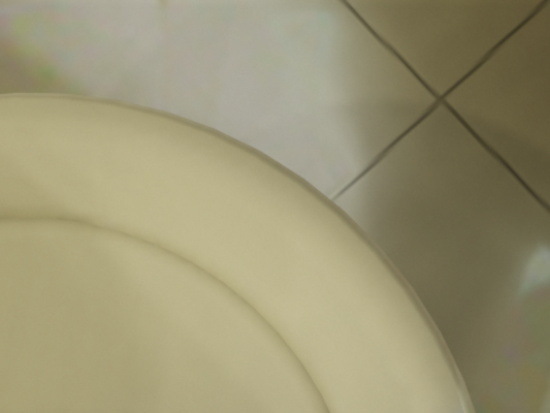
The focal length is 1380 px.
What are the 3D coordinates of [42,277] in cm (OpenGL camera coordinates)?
(-9.8, -3.0, -58.1)

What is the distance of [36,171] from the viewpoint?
58.8cm

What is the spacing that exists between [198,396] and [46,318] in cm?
7.2

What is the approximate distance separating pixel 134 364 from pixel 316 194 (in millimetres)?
110

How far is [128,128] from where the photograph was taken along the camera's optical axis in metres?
0.597

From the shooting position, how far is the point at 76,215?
58.9cm

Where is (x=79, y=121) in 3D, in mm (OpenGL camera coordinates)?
(-84, 37, -597)

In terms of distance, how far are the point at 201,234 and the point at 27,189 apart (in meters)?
0.077

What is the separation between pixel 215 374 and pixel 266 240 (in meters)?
0.061

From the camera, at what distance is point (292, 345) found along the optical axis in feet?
1.912

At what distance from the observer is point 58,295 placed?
0.579 metres

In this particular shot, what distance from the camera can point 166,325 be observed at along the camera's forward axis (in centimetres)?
57.9

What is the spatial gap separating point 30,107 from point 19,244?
0.199ft

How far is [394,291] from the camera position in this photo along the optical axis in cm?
59.0

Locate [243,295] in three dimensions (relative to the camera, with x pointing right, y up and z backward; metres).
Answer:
(-0.014, -0.038, -0.586)

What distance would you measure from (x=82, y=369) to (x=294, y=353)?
0.089 m

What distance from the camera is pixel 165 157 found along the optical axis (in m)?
0.592

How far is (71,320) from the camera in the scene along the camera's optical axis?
22.73 inches
